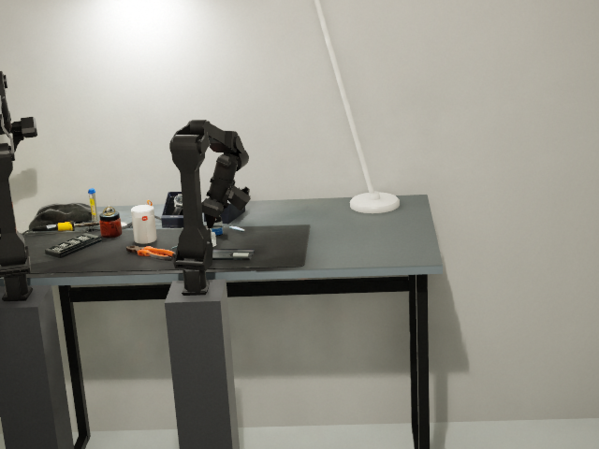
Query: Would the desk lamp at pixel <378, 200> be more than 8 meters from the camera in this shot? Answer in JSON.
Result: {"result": false}
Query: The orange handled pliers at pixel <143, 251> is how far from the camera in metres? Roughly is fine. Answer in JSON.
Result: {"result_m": 3.1}
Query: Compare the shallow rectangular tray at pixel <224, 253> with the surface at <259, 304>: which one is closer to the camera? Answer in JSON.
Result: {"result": "shallow rectangular tray at pixel <224, 253>"}
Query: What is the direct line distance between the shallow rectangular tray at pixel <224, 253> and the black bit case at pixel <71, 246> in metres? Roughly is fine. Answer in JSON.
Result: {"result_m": 0.4}
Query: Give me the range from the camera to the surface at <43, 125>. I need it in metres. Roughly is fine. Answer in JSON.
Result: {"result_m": 3.4}
